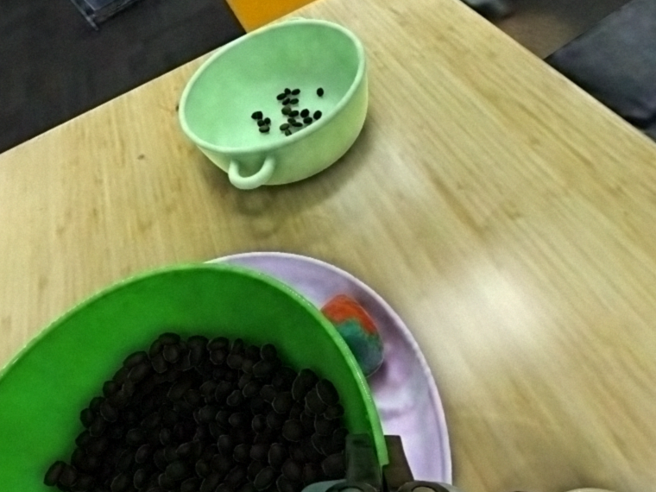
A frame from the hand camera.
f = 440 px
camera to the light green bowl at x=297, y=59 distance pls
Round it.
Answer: approx. 40 centimetres
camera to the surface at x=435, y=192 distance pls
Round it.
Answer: approx. 31 centimetres
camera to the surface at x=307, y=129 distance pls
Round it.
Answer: approx. 30 centimetres
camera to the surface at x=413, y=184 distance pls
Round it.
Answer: approx. 32 centimetres
